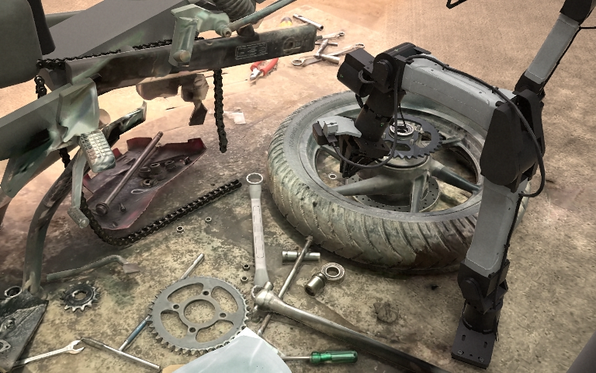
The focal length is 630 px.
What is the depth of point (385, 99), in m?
1.12
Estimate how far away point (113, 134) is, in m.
1.10
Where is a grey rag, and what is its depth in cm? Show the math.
Location: (388, 315)
Edges: (375, 312), (398, 312)
Size in pixels = 398 - 375 = 23 px
Real size: about 4.5 cm
Distance from the camera = focal length * real size / size in pixels = 630 * 4.5 / 23 = 123.3 cm
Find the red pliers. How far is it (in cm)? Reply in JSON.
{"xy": [252, 75], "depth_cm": 196.2}
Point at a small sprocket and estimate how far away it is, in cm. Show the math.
Location: (79, 289)
Edges: (59, 298), (102, 294)
Size in pixels = sqrt((102 - 59)^2 + (298 - 294)^2) = 43 px
Real size: about 8.1 cm
Distance from the camera = focal length * real size / size in pixels = 630 * 8.1 / 43 = 118.7 cm
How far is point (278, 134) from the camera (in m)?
1.52
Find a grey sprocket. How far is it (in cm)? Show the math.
Location: (206, 283)
Edges: (151, 333), (243, 294)
Size in pixels = sqrt((243 - 151)^2 + (333 - 294)^2) = 100 px
Real size: about 19.2 cm
Distance from the camera = focal length * real size / size in pixels = 630 * 19.2 / 100 = 121.0 cm
